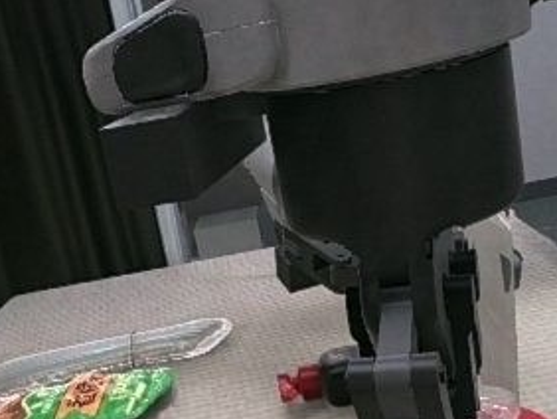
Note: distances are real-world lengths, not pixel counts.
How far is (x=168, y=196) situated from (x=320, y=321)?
1.954 ft

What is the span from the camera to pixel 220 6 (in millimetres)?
270

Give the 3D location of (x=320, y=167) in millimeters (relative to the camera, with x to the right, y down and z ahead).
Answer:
(12, -12, 278)

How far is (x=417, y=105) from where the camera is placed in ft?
0.872

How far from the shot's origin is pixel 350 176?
0.897 feet

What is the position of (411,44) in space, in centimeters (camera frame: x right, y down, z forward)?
(3.4, -4.2, 25.6)

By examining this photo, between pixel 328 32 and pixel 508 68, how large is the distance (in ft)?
0.194

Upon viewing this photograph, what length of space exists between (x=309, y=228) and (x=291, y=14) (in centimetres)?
6.4

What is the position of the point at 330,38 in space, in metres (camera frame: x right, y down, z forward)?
(0.013, -0.045, 0.258)

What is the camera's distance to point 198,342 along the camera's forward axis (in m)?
0.829

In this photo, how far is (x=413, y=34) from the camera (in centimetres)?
25.5

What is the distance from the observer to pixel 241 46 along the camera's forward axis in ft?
0.886

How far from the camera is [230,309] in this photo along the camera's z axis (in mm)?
949

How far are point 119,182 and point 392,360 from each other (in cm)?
9.6

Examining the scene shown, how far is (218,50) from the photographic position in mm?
275

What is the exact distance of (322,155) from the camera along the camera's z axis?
27.6 centimetres

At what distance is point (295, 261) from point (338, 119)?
12.49 inches
